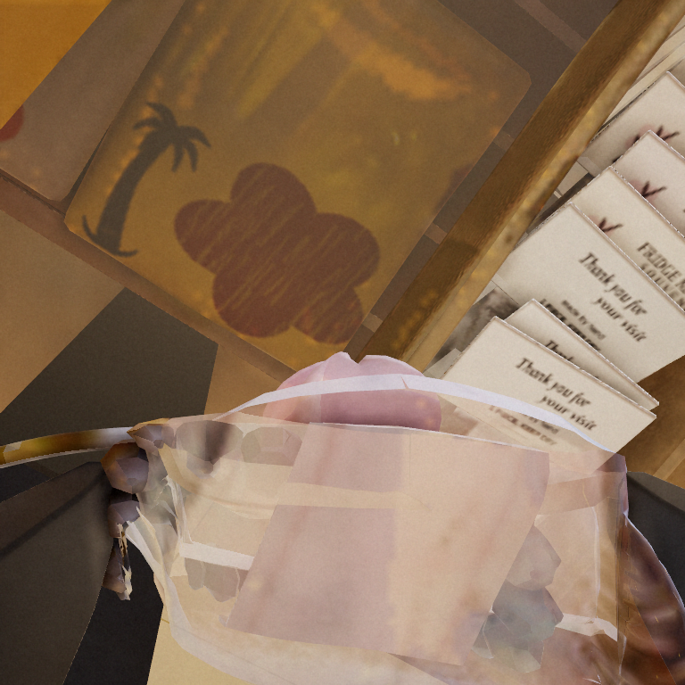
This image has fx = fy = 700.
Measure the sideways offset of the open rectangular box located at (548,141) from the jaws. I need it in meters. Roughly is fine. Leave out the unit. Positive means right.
+0.06
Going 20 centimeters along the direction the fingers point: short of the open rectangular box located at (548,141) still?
no
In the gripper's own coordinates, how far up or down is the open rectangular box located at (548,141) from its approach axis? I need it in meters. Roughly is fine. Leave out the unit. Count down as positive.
-0.05
